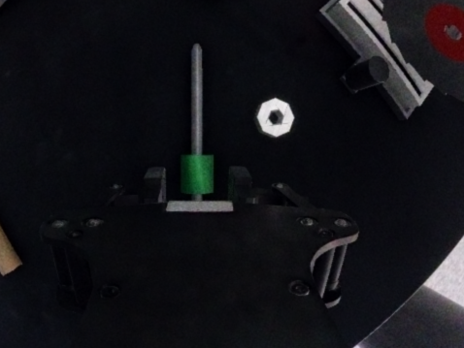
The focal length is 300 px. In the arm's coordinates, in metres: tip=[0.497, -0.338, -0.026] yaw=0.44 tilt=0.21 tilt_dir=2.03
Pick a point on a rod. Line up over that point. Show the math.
Rod: pixel (198, 167)
Going straight down, the gripper lands at: (196, 180)
Offset right in the image: about 0.001 m
Offset up in the image: about 0.007 m
Image right, in the arm's axes = (cos(yaw), sin(yaw)) = (cos(0.44), sin(0.44)) = (0.905, 0.426)
Image up, in the arm's axes = (-sin(yaw), cos(yaw)) = (-0.426, 0.905)
Move = offset right * image right + offset up * image up = 0.001 * (0.905, 0.426) + 0.007 * (-0.426, 0.905) = (-0.002, 0.007) m
Target = tip + move = (0.497, -0.338) + (-0.002, 0.007) = (0.495, -0.331) m
Distance to move = sqrt((-0.002)^2 + 0.007^2) = 0.007 m
Lined up before the move (within 0.02 m)? 0.007 < 0.02, so yes
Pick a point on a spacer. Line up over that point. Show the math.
Spacer: pixel (281, 112)
Going straight down, the gripper lands at: (196, 180)
Offset right in the image: about 0.052 m
Offset up in the image: about 0.040 m
Image right, in the arm's axes = (cos(yaw), sin(yaw)) = (cos(0.44), sin(0.44)) = (0.905, 0.426)
Image up, in the arm's axes = (-sin(yaw), cos(yaw)) = (-0.426, 0.905)
Move = offset right * image right + offset up * image up = 0.052 * (0.905, 0.426) + 0.040 * (-0.426, 0.905) = (0.030, 0.058) m
Target = tip + move = (0.497, -0.338) + (0.030, 0.058) = (0.527, -0.280) m
Distance to move = sqrt(0.030^2 + 0.058^2) = 0.065 m
Lined up before the move (within 0.02 m)? 0.065 >= 0.02, so no
